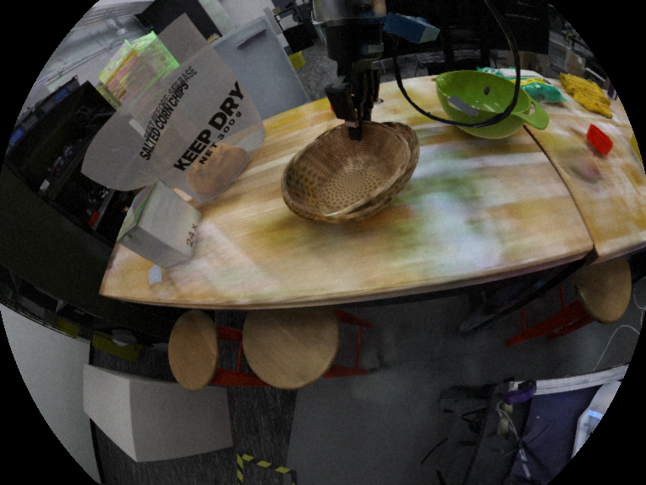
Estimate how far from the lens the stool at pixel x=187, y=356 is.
28.3 inches
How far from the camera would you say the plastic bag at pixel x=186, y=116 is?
13.7 inches
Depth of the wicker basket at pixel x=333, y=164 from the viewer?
15.1 inches
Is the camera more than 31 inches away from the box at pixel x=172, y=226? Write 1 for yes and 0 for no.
0
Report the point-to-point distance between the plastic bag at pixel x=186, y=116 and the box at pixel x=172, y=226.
9.2 inches
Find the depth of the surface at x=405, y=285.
10.7 inches
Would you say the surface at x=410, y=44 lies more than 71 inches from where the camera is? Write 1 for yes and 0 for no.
0
